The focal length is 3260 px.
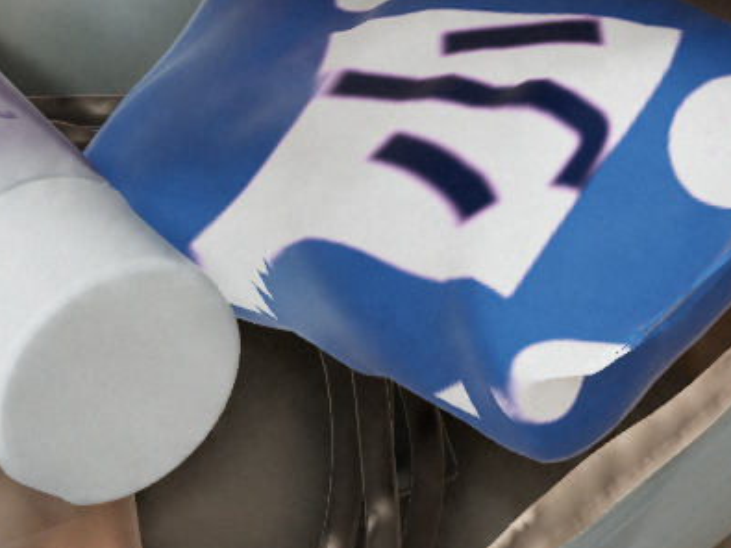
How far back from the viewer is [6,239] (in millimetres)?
371

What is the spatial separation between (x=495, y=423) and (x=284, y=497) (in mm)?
118

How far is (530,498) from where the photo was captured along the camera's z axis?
435 millimetres

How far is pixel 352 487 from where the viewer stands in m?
0.418

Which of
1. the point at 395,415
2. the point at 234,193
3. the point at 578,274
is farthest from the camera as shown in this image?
the point at 395,415

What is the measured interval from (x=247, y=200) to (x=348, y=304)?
0.029 m

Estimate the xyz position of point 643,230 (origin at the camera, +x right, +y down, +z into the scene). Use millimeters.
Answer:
(26, -4, 310)

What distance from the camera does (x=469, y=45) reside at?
34.3 centimetres

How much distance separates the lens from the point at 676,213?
310 millimetres

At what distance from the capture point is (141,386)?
0.373 meters

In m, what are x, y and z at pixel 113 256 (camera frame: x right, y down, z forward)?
(-0.028, -0.002, 0.365)

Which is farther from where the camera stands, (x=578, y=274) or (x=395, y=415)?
(x=395, y=415)

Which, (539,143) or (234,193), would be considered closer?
(539,143)

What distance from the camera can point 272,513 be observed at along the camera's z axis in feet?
1.423

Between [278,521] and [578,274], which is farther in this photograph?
[278,521]

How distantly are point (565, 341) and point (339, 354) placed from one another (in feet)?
0.173

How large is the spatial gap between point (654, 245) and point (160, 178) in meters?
0.085

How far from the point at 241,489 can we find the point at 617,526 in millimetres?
138

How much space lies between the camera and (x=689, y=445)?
0.941 feet

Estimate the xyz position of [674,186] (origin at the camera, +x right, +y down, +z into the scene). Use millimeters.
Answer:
(29, -8, 312)

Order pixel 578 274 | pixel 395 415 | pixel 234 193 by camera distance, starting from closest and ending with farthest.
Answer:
pixel 578 274, pixel 234 193, pixel 395 415

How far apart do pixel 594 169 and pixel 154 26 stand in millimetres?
150

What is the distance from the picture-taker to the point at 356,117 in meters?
0.347
